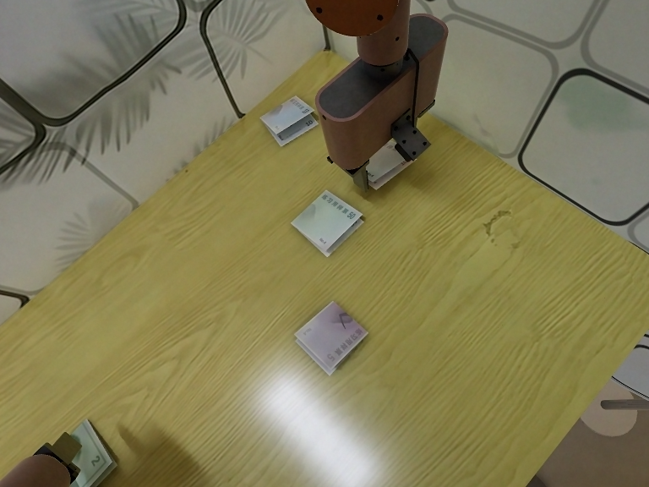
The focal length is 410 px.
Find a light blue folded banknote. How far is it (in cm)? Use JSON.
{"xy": [288, 117], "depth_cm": 59.3}
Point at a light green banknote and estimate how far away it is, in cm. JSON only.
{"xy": [313, 222], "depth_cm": 53.3}
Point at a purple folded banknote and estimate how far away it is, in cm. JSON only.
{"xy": [329, 333], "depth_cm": 46.9}
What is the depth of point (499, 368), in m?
0.445
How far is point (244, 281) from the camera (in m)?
0.526
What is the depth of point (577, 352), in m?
0.440
